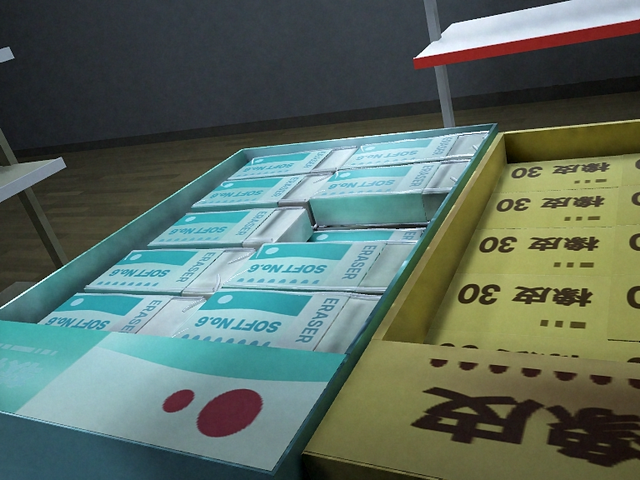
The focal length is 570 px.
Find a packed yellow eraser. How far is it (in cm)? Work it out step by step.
Location: (497, 250)
Edge pixels: (465, 251), (613, 251)
Span in pixels = 613 - 465 = 148 px
Real span ~ 3.7 cm
Depth = focal length * real span / span in pixels = 570 * 3.7 / 148 = 14.2 cm
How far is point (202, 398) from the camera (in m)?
0.103
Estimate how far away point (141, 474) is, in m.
0.102
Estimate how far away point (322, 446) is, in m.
0.089
